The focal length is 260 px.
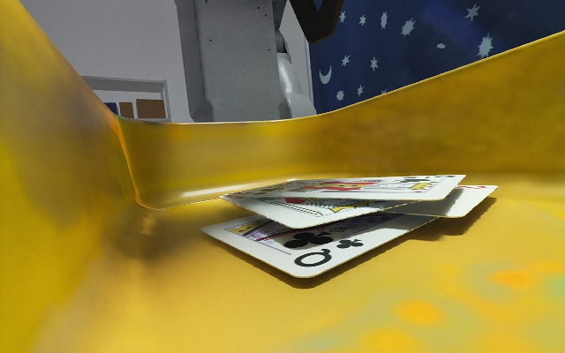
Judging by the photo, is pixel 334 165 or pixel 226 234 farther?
pixel 334 165

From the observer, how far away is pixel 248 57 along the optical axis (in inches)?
22.34

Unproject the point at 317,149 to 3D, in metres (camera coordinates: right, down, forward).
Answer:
(0.031, -0.024, 0.226)

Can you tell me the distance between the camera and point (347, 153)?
0.653ft

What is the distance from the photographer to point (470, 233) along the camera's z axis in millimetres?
65

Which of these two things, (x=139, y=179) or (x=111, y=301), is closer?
(x=111, y=301)

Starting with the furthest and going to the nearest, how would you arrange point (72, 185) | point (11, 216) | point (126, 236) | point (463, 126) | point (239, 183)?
1. point (239, 183)
2. point (463, 126)
3. point (126, 236)
4. point (72, 185)
5. point (11, 216)

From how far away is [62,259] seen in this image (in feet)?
0.117

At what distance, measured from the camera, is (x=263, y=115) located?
587mm

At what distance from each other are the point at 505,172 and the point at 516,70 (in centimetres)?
4.2

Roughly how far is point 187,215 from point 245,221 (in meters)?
0.049

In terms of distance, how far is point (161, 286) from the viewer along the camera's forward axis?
0.051 m

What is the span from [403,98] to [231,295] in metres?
0.152

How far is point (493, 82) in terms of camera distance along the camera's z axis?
4.44 inches

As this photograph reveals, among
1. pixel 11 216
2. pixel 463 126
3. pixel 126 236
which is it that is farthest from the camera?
pixel 463 126

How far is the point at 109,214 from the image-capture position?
0.071 metres

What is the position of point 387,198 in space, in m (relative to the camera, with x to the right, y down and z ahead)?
(0.028, 0.006, 0.070)

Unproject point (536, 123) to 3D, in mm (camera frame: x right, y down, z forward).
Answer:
(98, -21, 100)

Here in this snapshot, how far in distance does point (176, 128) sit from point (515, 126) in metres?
0.200

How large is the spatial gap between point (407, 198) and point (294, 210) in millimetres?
31

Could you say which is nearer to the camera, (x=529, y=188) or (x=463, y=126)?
(x=529, y=188)

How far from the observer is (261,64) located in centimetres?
58.5

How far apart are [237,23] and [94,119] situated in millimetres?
557
